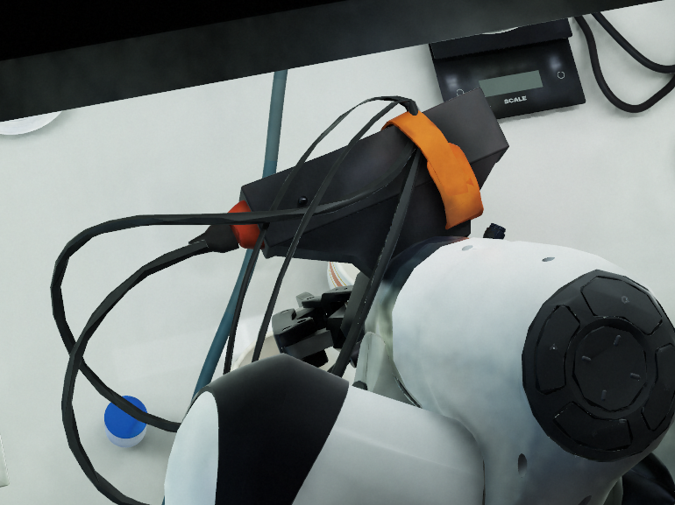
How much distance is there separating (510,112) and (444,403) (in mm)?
539

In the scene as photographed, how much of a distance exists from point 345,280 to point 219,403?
417mm

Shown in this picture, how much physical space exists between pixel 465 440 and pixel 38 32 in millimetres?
271

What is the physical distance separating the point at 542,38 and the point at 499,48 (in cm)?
3.6

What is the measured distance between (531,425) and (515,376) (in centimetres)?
1.9

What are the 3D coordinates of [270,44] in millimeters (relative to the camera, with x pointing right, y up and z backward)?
(-20, 61, -401)

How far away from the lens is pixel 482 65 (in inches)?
42.79

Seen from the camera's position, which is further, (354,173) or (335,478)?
(354,173)

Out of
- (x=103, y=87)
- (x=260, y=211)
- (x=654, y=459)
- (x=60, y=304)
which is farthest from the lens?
(x=654, y=459)

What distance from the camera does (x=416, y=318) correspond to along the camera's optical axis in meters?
0.606

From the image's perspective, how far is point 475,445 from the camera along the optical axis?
1.839ft

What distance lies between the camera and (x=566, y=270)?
527mm

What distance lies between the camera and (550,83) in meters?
1.092

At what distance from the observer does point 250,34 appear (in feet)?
1.277

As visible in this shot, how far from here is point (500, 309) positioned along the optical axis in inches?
20.79

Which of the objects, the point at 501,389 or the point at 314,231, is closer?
the point at 501,389

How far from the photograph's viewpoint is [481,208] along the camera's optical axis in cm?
68.1

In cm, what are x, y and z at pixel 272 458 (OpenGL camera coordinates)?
(-2.4, -7.7, -51.3)

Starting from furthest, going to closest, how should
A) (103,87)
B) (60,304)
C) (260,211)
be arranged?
(60,304) → (260,211) → (103,87)

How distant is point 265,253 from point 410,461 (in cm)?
16.6

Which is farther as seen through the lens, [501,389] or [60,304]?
[60,304]

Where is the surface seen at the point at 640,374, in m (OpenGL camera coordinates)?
(0.114, -0.046, -0.518)

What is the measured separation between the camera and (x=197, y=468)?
0.529 meters
